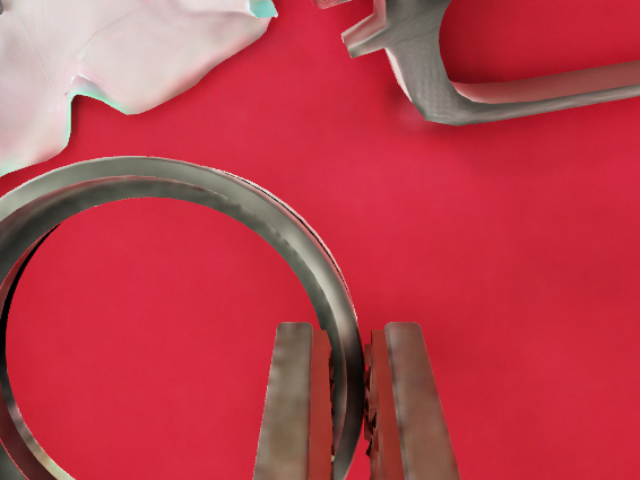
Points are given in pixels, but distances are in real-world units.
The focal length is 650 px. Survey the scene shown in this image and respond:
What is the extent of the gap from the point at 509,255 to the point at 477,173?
2.5 cm

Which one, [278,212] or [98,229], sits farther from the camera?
[98,229]

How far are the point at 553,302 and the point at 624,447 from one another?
0.05 metres

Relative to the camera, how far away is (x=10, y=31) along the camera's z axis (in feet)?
0.57

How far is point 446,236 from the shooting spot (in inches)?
7.03

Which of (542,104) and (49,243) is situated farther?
(49,243)

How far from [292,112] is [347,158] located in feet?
0.07

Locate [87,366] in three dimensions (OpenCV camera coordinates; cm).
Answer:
(-6.5, 3.6, 18.2)

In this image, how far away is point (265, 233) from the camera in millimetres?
108

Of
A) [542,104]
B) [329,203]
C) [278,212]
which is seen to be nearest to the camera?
[278,212]

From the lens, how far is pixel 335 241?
0.587 ft

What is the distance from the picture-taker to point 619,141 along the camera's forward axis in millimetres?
176

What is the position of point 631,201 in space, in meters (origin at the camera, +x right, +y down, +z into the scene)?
(0.086, -0.011, 0.177)

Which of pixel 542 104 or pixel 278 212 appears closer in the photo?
pixel 278 212

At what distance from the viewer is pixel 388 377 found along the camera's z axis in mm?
87

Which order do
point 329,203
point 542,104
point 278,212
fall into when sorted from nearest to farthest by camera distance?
point 278,212, point 542,104, point 329,203

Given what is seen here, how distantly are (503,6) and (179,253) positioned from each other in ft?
0.36

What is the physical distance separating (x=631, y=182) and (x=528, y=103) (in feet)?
0.15

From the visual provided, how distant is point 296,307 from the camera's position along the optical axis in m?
0.18

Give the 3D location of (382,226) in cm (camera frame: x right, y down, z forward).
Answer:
(1.7, -0.4, 17.9)

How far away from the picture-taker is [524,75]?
175 millimetres

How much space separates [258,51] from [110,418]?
11.0 centimetres

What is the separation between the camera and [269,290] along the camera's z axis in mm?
180
